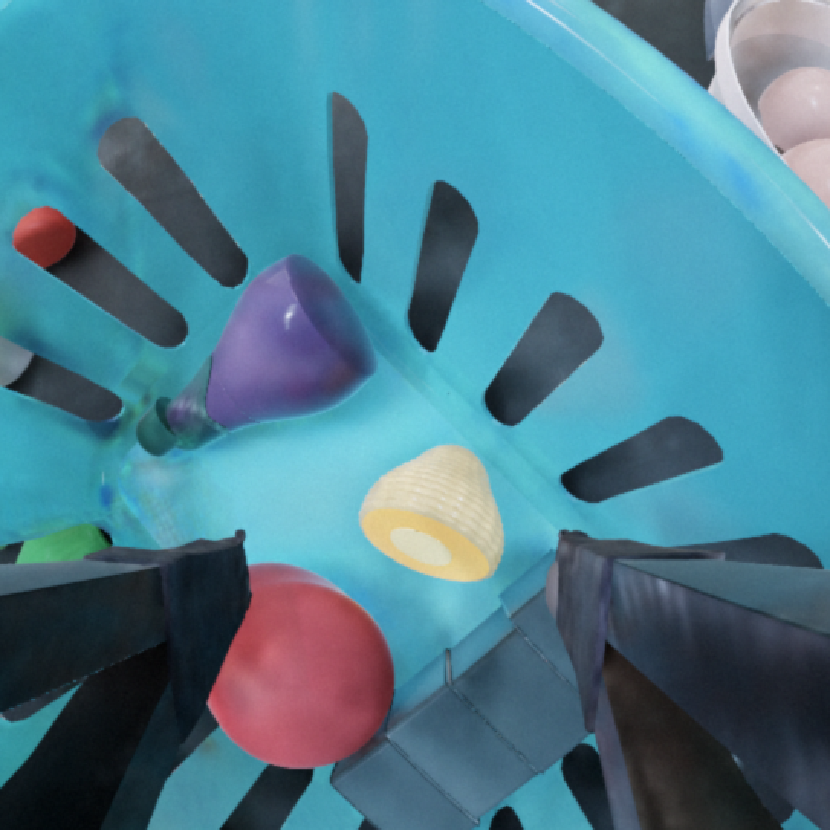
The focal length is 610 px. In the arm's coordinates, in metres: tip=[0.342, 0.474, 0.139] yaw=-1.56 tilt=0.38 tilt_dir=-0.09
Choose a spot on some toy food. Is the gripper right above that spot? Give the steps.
Toy food: at (440, 520)
Where the gripper would land: (413, 532)
Offset right in the image ≈ 0.007 m
Offset up in the image ≈ 0.004 m
Image right, in the arm's axes = (cos(yaw), sin(yaw)) = (cos(-1.56), sin(-1.56)) = (0.011, -1.000)
Image up, in the arm's axes = (-sin(yaw), cos(yaw)) = (1.000, 0.011)
Move = offset right × image right + offset up × image up = 0.007 × (0.011, -1.000) + 0.004 × (1.000, 0.011) = (0.004, -0.007) m
Target = tip + move = (0.342, 0.474) + (0.004, -0.007) = (0.346, 0.467) m
Distance to move = √(0.004² + (-0.007)²) = 0.008 m
Lined up (within 0.02 m)? 0.008 < 0.02, so yes
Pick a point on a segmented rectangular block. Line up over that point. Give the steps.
Segmented rectangular block: at (450, 748)
Where the gripper would land: (413, 532)
Offset right in the image ≈ 0.009 m
Offset up in the image ≈ -0.056 m
Image right, in the arm's axes = (cos(yaw), sin(yaw)) = (cos(-1.56), sin(-1.56)) = (0.011, -1.000)
Image up, in the arm's axes = (-sin(yaw), cos(yaw)) = (1.000, 0.011)
Move = offset right × image right + offset up × image up = 0.009 × (0.011, -1.000) + (-0.056) × (1.000, 0.011) = (-0.056, -0.010) m
Target = tip + move = (0.342, 0.474) + (-0.056, -0.010) = (0.286, 0.464) m
Distance to move = √((-0.056)² + (-0.010)²) = 0.057 m
Lined up to begin with (within 0.02 m)? 0.057 ≥ 0.02, so no
